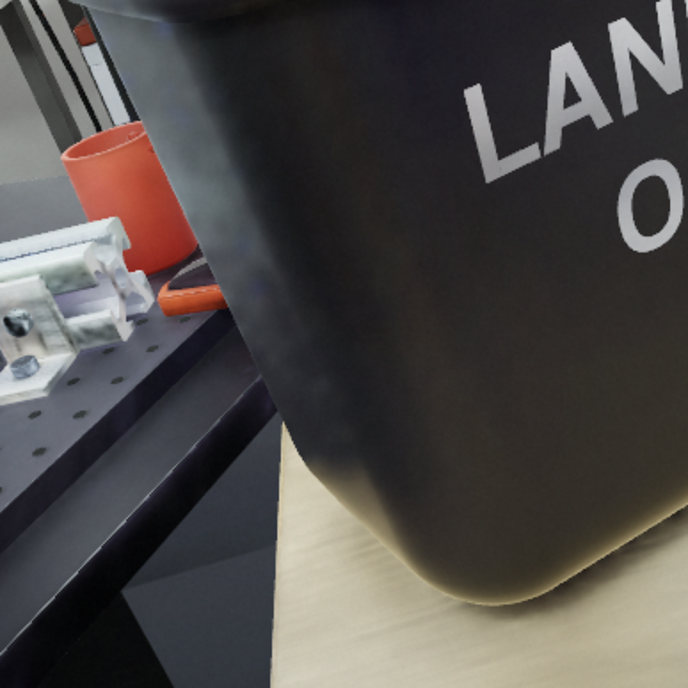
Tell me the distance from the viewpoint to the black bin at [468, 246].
20.2 cm
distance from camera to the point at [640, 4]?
20.0 cm
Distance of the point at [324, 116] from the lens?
18.9 cm
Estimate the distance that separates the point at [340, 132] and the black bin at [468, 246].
3.1 cm
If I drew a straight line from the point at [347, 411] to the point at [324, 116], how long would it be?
6.4 cm
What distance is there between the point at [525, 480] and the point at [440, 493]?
1.7 cm
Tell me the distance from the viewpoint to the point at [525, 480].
22.6 cm
